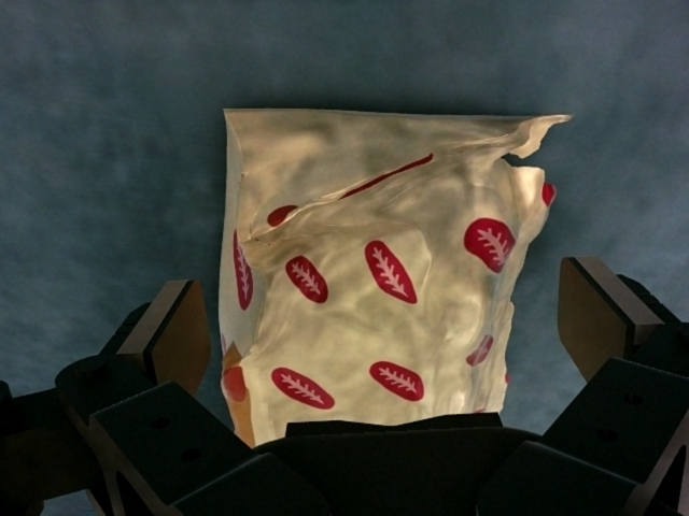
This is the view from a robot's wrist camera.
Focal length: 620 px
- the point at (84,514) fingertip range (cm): 19
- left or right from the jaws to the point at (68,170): left
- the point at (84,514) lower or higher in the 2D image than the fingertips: lower
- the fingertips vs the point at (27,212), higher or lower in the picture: lower
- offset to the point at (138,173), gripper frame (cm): left 6, up 3, forward 1
